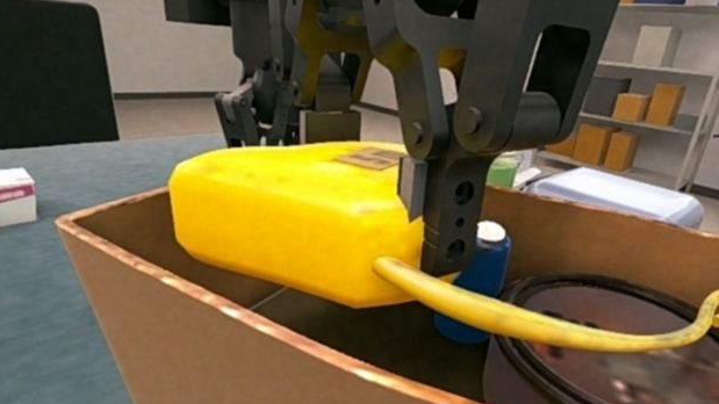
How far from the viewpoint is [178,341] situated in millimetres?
128

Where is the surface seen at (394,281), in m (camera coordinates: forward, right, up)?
(0.108, 0.010, -0.020)

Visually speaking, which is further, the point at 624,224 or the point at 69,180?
the point at 69,180

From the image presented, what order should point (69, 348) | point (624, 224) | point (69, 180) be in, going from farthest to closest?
1. point (69, 180)
2. point (69, 348)
3. point (624, 224)

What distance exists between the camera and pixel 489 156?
0.102 metres

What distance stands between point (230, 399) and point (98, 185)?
589mm

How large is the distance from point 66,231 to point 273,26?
99 mm

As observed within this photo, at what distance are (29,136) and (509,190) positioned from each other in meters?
1.526

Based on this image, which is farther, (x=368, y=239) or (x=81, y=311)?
(x=81, y=311)

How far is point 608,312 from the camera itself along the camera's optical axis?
0.159 metres

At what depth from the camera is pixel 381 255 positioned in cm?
11.1

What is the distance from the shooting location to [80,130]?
4.654 ft

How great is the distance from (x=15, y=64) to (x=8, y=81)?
0.164 ft

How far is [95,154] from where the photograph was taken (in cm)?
75.7

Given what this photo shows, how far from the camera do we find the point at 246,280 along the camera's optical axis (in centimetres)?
21.9

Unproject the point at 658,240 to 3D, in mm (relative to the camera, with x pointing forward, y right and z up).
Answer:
(168, 125, -16)

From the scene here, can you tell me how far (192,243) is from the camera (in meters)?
0.136
